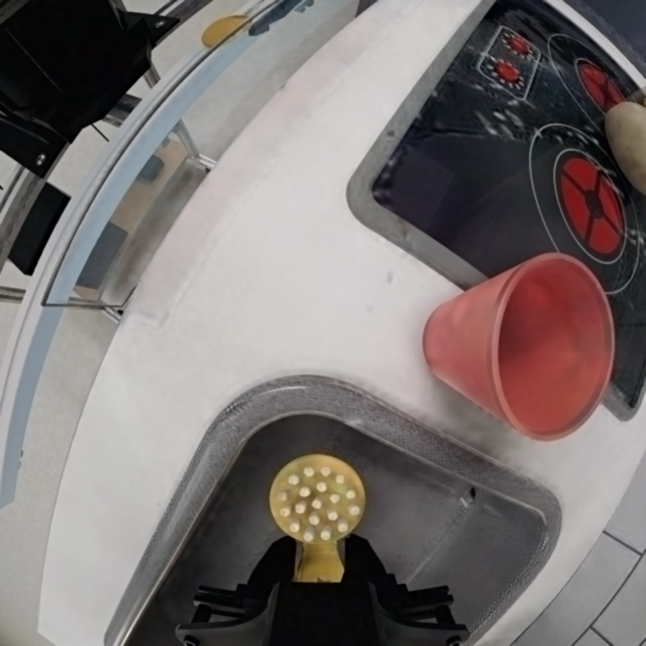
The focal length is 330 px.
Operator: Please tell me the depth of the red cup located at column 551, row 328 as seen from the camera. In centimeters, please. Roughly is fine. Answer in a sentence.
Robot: The distance from the camera to the red cup located at column 551, row 328 is 8 cm.
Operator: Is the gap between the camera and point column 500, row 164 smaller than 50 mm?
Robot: No
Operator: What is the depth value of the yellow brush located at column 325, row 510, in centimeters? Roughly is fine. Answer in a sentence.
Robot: The yellow brush located at column 325, row 510 has a depth from the camera of 12 cm.
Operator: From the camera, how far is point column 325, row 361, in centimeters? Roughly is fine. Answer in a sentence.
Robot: Point column 325, row 361 appears at a camera distance of 11 cm.
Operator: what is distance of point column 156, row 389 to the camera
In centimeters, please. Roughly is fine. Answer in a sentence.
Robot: Looking through the camera, point column 156, row 389 is about 10 cm away.
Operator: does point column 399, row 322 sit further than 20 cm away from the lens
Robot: No
